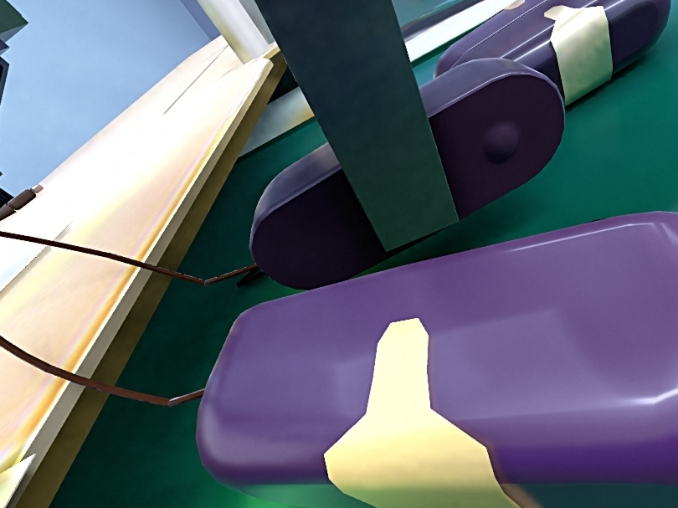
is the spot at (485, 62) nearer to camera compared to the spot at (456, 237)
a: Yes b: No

a

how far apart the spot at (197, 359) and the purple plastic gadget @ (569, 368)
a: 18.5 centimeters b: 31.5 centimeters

a

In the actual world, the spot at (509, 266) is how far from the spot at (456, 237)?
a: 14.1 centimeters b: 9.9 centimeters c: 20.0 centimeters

b

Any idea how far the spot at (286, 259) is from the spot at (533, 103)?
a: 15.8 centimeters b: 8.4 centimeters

b

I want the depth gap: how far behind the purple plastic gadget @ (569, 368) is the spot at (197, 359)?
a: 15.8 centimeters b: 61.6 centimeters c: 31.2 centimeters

a

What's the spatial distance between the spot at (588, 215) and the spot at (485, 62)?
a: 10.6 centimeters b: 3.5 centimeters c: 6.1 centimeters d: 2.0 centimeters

c

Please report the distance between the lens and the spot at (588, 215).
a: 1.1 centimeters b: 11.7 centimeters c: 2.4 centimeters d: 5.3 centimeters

b

